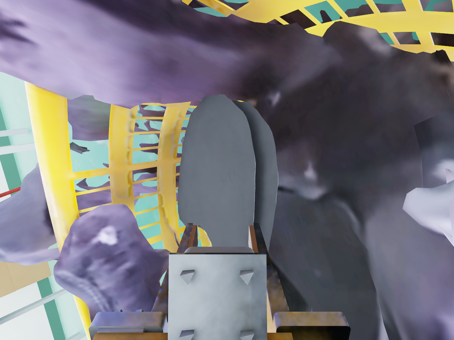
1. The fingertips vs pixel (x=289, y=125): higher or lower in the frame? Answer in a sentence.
The fingertips are lower in the frame.
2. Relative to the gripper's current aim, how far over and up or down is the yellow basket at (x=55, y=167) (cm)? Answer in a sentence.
The horizontal and vertical correction to target the yellow basket at (x=55, y=167) is 16.0 cm left and 1.6 cm up.
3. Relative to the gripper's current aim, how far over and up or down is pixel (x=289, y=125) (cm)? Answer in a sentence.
The horizontal and vertical correction to target pixel (x=289, y=125) is 5.7 cm right and 5.8 cm up.
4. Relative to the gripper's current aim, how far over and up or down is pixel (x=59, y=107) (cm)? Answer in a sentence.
The horizontal and vertical correction to target pixel (x=59, y=107) is 13.6 cm left and 7.4 cm up.
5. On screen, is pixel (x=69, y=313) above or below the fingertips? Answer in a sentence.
In the 2D image, pixel (x=69, y=313) is below the fingertips.
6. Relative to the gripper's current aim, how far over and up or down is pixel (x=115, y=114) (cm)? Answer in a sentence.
The horizontal and vertical correction to target pixel (x=115, y=114) is 10.2 cm left and 6.4 cm up.
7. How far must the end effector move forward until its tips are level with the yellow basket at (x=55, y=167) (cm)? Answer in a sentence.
Moving straight along its axis, the tool tip reaches the level of the yellow basket at (x=55, y=167) after 8.8 cm.
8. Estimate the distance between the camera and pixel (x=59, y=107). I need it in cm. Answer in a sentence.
The image puts pixel (x=59, y=107) at a depth of 22.5 cm.
